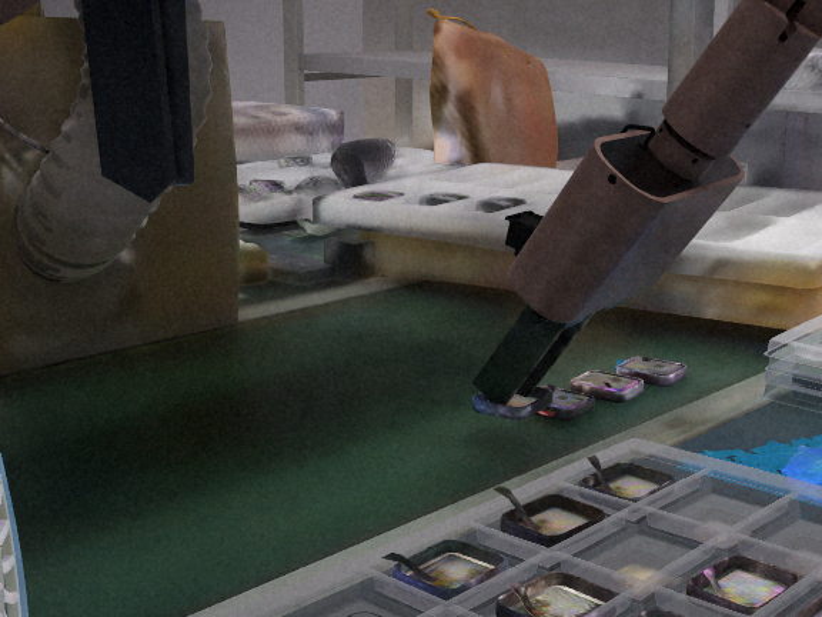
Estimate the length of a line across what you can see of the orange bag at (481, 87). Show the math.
Physical size ≈ 15.9 cm
Edges: (429, 89), (550, 86)
Apparent size = sqrt((550 - 429)^2 + (89 - 86)^2) = 121 px
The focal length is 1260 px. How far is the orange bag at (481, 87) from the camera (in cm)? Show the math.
Depth = focal length * physical size / apparent size = 1260 * 15.9 / 121 = 165.6 cm
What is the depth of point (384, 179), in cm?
154.0
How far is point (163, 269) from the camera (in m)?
0.99
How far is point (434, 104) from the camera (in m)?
1.64
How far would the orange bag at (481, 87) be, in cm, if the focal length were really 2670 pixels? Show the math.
Depth = focal length * physical size / apparent size = 2670 * 15.9 / 121 = 350.9 cm
